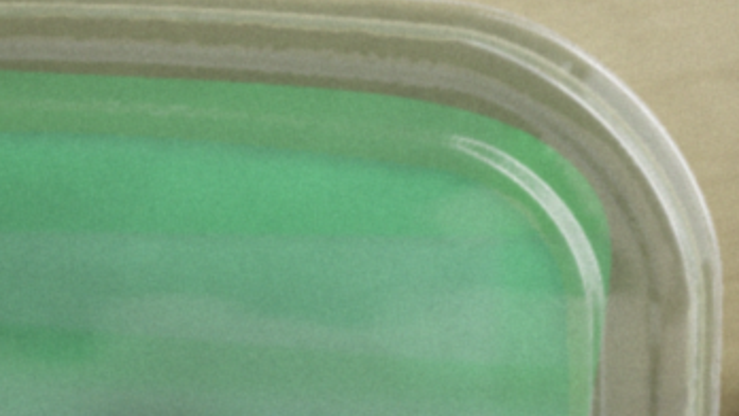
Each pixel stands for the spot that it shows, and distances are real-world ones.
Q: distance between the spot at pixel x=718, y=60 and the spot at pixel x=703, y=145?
Around 11 millimeters.
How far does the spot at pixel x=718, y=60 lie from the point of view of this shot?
Around 158 millimeters.
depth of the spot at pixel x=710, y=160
Around 160 millimeters.
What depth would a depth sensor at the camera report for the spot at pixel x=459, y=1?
Around 162 millimeters.
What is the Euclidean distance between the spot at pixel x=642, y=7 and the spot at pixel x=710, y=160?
Around 21 millimeters.
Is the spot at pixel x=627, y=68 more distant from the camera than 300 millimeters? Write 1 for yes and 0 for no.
0
